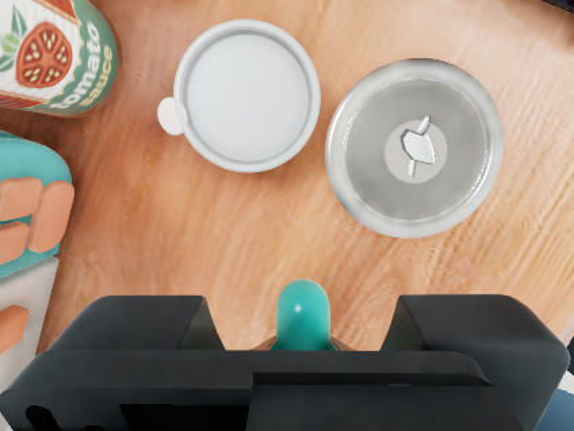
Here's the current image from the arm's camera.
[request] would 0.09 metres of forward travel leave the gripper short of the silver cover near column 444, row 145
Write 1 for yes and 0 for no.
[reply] 0
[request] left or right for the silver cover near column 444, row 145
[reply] right
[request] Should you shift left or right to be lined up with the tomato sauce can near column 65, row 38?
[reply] left
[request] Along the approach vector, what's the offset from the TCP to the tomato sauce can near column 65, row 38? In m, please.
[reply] 0.032
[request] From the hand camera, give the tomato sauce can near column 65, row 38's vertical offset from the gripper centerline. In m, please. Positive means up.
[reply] +0.139
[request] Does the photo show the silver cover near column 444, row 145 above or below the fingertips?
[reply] above
